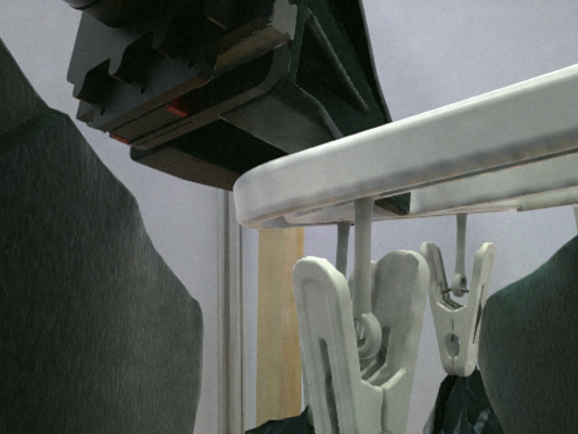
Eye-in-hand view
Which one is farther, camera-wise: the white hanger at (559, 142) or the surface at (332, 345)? surface at (332, 345)
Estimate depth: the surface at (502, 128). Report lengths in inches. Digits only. 4
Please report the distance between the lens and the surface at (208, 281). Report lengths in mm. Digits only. 857
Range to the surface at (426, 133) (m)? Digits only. 0.12
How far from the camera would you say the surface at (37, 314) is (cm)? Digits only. 4
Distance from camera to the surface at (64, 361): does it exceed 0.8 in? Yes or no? Yes
